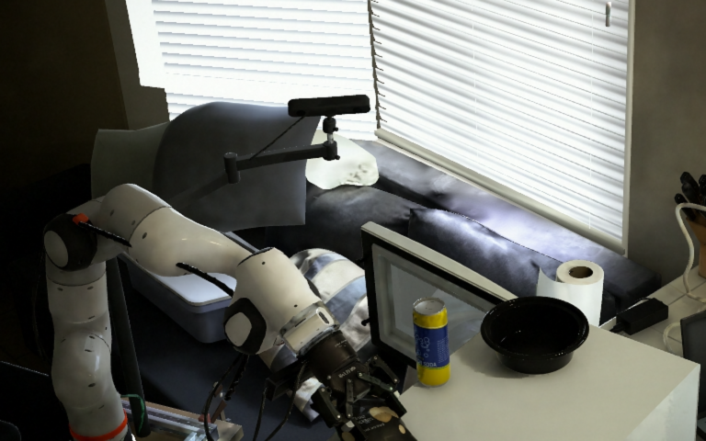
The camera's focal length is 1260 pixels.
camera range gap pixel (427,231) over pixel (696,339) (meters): 1.03
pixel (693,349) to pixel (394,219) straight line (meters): 1.34
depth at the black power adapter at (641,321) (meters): 2.67
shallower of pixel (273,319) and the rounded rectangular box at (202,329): pixel (273,319)
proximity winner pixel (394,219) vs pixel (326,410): pixel (326,410)
